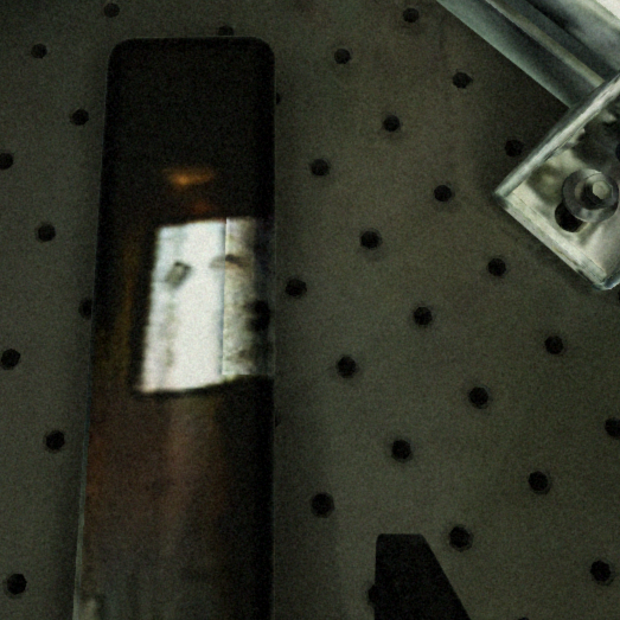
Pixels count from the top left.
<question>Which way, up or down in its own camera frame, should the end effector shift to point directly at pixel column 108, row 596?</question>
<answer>down</answer>
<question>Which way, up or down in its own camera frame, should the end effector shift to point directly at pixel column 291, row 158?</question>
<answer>up</answer>
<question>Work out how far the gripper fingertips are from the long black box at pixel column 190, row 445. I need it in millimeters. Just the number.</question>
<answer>37</answer>
